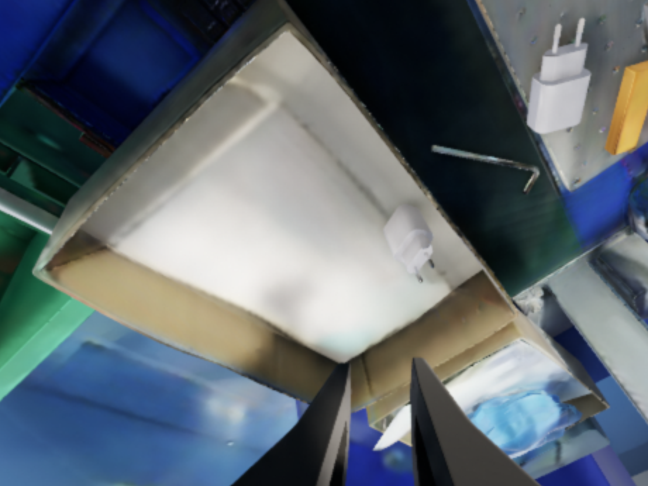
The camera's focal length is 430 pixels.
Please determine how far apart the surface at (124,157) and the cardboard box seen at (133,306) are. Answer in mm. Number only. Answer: 121
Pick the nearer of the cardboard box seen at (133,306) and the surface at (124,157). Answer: surface at (124,157)
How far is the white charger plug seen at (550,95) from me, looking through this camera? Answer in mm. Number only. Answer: 329
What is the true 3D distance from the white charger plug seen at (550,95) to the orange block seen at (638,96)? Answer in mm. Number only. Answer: 100
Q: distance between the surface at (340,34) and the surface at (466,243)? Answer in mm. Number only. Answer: 195
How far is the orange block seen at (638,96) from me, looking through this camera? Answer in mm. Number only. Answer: 357
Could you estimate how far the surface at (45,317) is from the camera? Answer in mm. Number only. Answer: 491
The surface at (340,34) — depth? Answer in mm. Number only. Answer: 318
